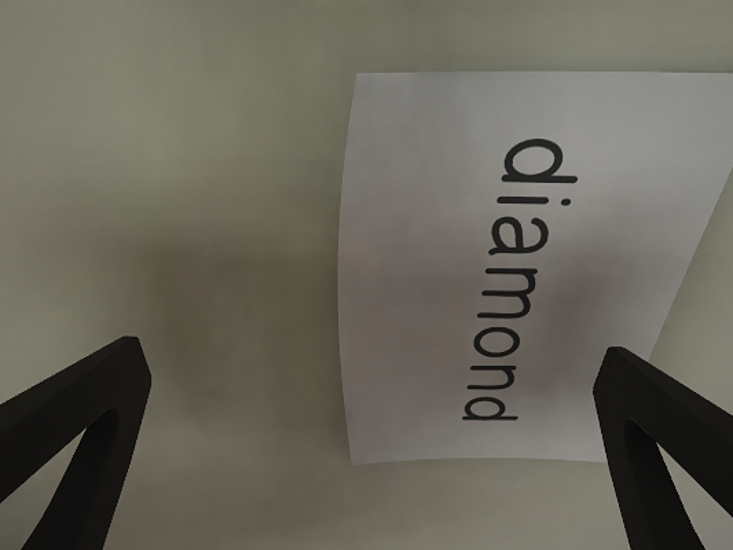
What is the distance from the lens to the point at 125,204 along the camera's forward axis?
128mm

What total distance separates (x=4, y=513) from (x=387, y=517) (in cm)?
14.7

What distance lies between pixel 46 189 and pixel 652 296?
0.513 feet

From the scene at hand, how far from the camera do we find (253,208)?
128 millimetres

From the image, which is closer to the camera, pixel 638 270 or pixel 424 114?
pixel 424 114

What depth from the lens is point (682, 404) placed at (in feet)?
0.27

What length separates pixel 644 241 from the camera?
0.422ft

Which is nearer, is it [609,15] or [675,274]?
[609,15]

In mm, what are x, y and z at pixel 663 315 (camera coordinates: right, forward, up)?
(82, 142, -11)

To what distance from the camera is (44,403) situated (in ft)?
0.27

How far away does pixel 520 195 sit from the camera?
0.12 meters

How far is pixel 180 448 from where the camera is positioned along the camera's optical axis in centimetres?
17.9

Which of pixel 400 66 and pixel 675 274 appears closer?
pixel 400 66

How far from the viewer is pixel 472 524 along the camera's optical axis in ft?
0.67

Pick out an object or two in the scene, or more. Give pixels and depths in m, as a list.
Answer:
- white diamond word card [582,213]: 0.125 m

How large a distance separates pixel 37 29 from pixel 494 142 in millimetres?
97

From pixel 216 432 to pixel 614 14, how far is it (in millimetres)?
161

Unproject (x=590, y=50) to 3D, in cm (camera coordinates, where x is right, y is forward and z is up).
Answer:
(4.6, 10.6, 4.7)
